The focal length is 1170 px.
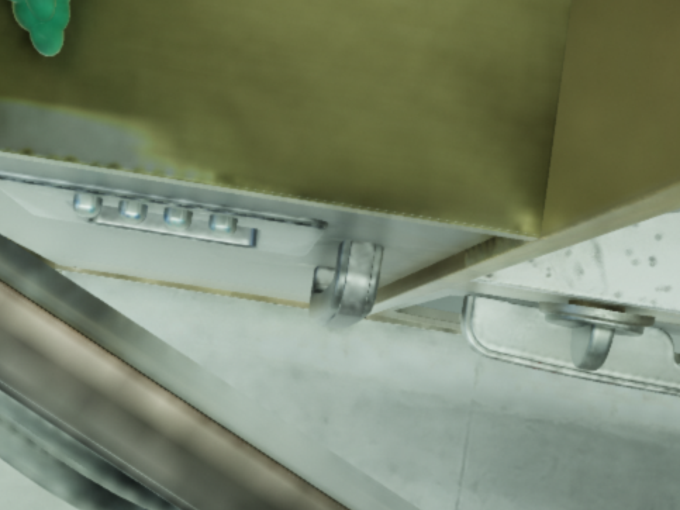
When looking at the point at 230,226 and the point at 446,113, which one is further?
the point at 230,226

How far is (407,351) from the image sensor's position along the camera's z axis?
1116mm

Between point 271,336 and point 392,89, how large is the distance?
2.472 feet

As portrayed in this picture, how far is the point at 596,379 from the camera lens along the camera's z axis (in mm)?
689

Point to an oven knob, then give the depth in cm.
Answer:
(587, 336), 59.2 cm

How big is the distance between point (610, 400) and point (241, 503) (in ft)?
3.471

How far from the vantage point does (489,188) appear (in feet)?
1.204

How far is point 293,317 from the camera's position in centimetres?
110.8

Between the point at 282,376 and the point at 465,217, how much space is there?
0.754 m

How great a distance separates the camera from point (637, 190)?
0.282 metres

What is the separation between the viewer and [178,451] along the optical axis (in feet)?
0.368

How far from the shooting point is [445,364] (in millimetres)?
1118

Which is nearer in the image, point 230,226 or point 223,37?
point 223,37

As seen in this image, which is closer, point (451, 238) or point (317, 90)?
point (317, 90)

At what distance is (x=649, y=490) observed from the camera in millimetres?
1126

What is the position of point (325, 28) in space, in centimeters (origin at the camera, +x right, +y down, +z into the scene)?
(-0.4, -7.1, 36.7)

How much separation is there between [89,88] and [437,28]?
11.1cm

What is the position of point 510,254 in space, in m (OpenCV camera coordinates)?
(0.060, 0.000, 0.415)
